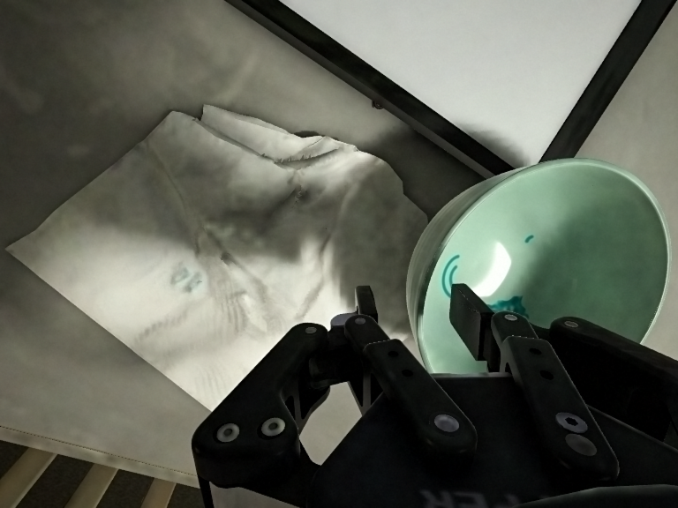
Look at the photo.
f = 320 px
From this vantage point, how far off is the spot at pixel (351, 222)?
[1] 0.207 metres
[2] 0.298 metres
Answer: 1
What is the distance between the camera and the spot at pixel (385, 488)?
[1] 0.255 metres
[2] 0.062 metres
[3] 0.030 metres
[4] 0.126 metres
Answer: 2
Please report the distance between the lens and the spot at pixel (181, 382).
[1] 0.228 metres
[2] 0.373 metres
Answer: 1
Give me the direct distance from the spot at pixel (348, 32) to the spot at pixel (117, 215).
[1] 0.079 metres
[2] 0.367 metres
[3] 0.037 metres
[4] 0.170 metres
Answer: 4
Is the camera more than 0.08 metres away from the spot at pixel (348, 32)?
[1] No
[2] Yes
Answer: 2
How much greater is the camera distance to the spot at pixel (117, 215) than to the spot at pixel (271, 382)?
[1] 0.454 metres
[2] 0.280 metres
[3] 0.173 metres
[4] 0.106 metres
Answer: 4
